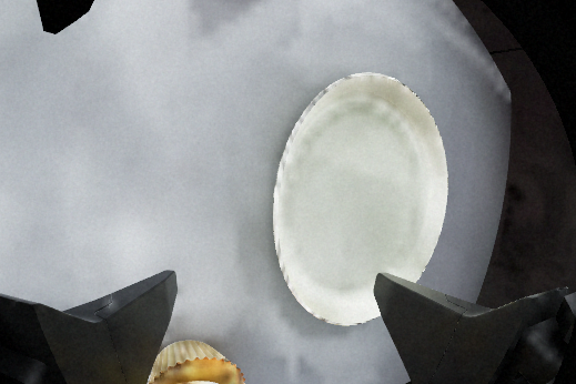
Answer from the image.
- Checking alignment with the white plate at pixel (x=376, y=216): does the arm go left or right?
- Right
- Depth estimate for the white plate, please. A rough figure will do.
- Approx. 22 centimetres
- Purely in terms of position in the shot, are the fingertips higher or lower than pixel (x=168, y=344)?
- Higher
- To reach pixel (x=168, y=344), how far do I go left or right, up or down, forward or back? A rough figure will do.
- Left: 7 centimetres, down: 7 centimetres, forward: 4 centimetres
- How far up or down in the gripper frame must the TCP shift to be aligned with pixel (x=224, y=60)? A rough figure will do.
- Up: 11 centimetres
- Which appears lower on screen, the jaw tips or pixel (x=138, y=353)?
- Pixel (x=138, y=353)
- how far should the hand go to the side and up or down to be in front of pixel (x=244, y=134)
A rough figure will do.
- Left: 2 centimetres, up: 6 centimetres
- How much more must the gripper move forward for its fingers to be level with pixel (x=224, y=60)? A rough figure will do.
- Approx. 7 centimetres
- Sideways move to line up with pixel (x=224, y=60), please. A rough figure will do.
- Left: 3 centimetres
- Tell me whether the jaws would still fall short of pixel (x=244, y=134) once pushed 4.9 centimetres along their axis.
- Yes
